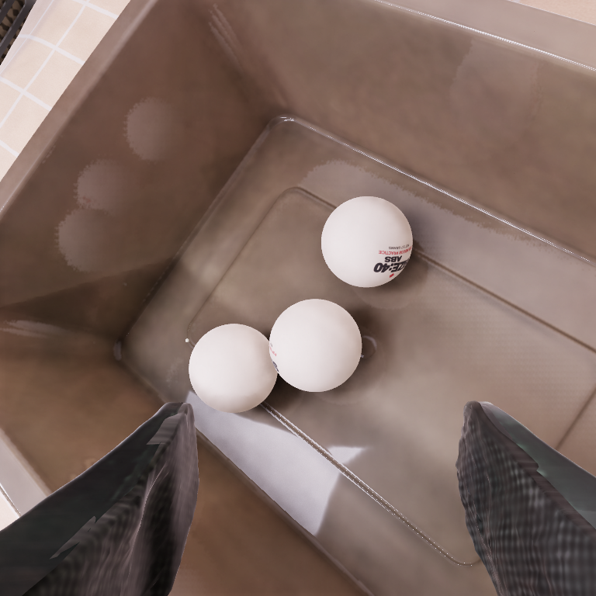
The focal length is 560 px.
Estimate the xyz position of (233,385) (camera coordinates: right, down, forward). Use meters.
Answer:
(-0.027, 0.037, 0.237)

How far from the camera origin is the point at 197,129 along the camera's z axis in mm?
286

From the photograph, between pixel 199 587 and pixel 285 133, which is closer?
pixel 199 587

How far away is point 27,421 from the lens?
0.221m

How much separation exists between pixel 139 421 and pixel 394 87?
0.186m

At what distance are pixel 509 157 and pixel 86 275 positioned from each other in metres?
0.203

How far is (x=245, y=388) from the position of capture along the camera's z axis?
0.239 m

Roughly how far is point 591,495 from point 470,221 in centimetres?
19.2

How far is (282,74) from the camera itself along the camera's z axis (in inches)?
11.06

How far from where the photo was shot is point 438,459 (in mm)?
231

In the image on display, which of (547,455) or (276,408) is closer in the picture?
(547,455)

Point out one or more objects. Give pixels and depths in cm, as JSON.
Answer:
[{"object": "white table tennis ball", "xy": [330, 348], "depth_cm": 22.5}]

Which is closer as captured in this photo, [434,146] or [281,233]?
[434,146]

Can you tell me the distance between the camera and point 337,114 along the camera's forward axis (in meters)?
0.277

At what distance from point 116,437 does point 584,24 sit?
22.9 centimetres

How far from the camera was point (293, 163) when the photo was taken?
30.2 cm

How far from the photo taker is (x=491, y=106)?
0.663 feet

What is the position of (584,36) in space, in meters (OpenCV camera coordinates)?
(0.085, -0.078, 0.167)
